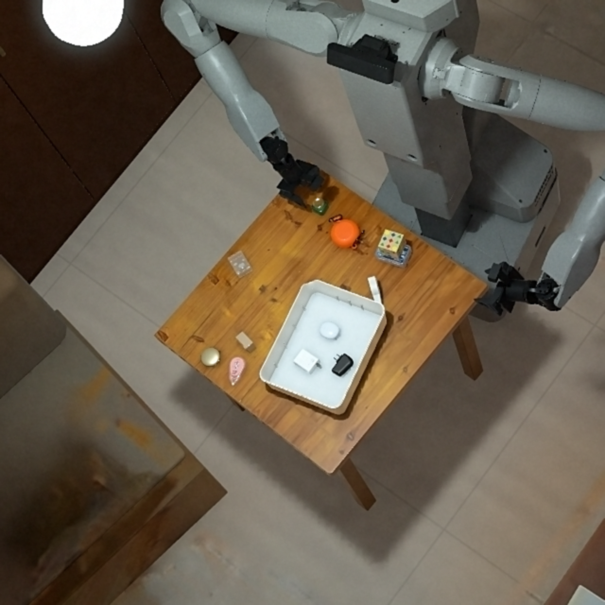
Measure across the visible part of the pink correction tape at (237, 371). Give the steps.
Physical span ≈ 7.1 cm
Edges: (237, 356), (237, 381)
Span in the image = 381 − 356 = 25 px
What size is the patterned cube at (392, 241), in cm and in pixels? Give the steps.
Physical span ≈ 6.8 cm
Edges: (388, 256), (396, 232)
Span in the image = √((396 − 388)² + (256 − 232)²) = 25 px
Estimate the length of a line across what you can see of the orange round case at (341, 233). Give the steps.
Physical span ≈ 8.0 cm
Edges: (335, 244), (350, 220)
Span in the image = √((350 − 335)² + (244 − 220)²) = 28 px
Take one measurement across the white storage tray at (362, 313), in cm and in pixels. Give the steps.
Physical span ≈ 33.1 cm
Edges: (299, 398), (349, 292)
Span in the image = √((349 − 299)² + (398 − 292)²) = 117 px
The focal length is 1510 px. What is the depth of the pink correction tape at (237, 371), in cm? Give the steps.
Depth = focal length × physical span ÷ span in the image = 1510 × 7.1 ÷ 25 = 428.8 cm
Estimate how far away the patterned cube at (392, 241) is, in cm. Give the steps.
Depth = focal length × physical span ÷ span in the image = 1510 × 6.8 ÷ 25 = 410.7 cm
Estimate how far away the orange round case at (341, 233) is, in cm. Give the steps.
Depth = focal length × physical span ÷ span in the image = 1510 × 8.0 ÷ 28 = 431.4 cm
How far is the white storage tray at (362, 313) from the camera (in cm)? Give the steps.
Depth = focal length × physical span ÷ span in the image = 1510 × 33.1 ÷ 117 = 427.2 cm
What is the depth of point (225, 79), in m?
4.01
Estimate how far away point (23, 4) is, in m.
4.33
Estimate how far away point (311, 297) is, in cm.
419.6
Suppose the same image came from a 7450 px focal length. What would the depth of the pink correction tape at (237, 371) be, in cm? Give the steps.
Depth = focal length × physical span ÷ span in the image = 7450 × 7.1 ÷ 25 = 2115.8 cm
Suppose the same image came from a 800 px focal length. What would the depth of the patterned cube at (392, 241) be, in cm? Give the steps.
Depth = focal length × physical span ÷ span in the image = 800 × 6.8 ÷ 25 = 217.6 cm
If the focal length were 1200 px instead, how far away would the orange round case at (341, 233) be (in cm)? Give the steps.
Depth = focal length × physical span ÷ span in the image = 1200 × 8.0 ÷ 28 = 342.9 cm
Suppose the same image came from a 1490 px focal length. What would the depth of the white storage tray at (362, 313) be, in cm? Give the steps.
Depth = focal length × physical span ÷ span in the image = 1490 × 33.1 ÷ 117 = 421.5 cm
